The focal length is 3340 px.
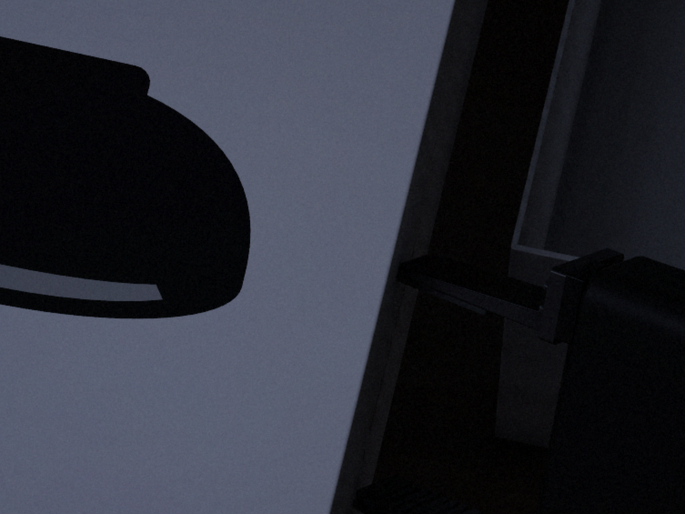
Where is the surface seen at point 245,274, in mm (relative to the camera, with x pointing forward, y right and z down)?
(1106, -32, 6)

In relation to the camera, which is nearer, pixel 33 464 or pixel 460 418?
pixel 33 464

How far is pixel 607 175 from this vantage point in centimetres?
148.6

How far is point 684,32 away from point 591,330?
1.451ft

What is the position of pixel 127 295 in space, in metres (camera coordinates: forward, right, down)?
(1.103, -0.071, 0.013)

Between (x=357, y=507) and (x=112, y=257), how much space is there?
14.0 centimetres

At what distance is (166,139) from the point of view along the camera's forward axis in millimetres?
1124

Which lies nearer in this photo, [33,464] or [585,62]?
[33,464]

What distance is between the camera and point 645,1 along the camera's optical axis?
1522mm

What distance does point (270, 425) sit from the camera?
1087 mm

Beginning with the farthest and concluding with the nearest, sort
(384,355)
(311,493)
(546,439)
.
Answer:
(546,439) > (384,355) > (311,493)

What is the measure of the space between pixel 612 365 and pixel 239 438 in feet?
0.408

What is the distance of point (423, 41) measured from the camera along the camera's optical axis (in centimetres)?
113.8

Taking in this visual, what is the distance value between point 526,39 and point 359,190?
415 millimetres

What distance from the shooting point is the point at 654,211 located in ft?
4.849

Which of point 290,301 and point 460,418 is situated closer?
point 290,301

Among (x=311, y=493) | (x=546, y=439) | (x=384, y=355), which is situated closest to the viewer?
(x=311, y=493)

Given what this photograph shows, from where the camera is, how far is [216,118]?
1127 mm

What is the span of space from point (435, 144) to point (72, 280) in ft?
0.555

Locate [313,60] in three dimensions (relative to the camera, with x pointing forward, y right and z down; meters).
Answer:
(1.135, -0.010, -0.067)

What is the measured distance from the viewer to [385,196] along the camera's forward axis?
1.117 m

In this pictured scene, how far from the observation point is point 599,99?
4.926ft

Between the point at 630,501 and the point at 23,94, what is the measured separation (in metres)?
0.246
